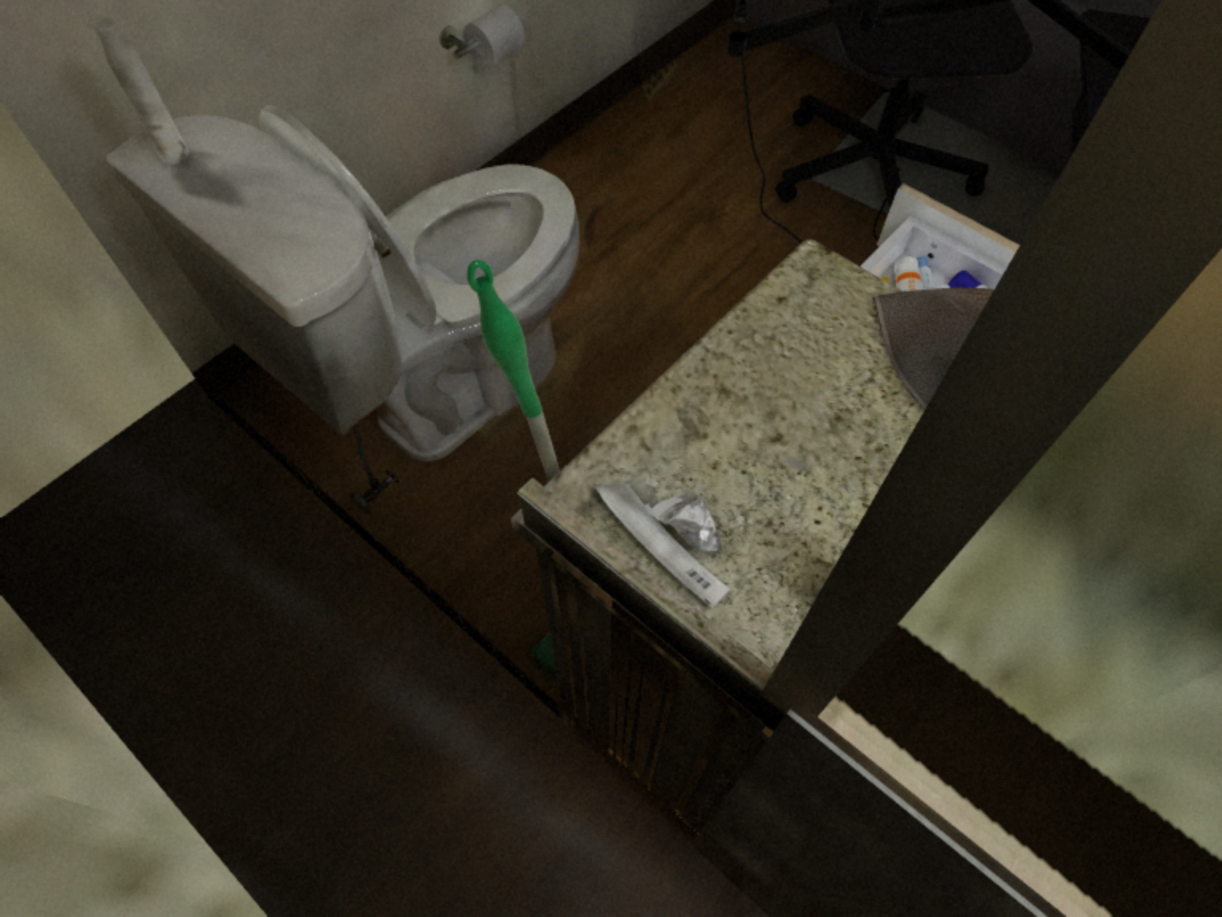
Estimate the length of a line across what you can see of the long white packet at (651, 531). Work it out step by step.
True span ≈ 17.7 cm
Edge pixels: (605, 484), (719, 601)
Span in pixels = sqrt((719 - 605)^2 + (601 - 484)^2) = 163 px
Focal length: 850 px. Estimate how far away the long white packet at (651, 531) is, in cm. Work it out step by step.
Distance = focal length * true span / span in pixels = 850 * 17.7 / 163 = 92.3 cm
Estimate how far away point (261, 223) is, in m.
1.201
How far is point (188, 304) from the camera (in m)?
1.810
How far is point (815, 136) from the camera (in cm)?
250.1
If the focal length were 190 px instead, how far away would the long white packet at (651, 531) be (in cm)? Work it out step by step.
Distance = focal length * true span / span in pixels = 190 * 17.7 / 163 = 20.6 cm
